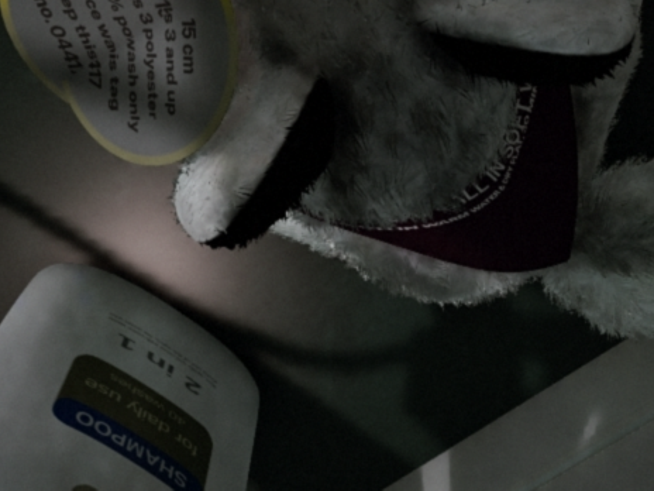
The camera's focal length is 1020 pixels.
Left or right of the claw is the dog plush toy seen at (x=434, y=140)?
right
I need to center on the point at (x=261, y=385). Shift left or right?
left
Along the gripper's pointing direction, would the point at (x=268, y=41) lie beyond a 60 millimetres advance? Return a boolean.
false
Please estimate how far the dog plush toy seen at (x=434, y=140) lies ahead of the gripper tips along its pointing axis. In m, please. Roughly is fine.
0.03
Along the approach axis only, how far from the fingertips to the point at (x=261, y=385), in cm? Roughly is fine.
12
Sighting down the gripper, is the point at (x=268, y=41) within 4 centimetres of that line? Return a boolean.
true
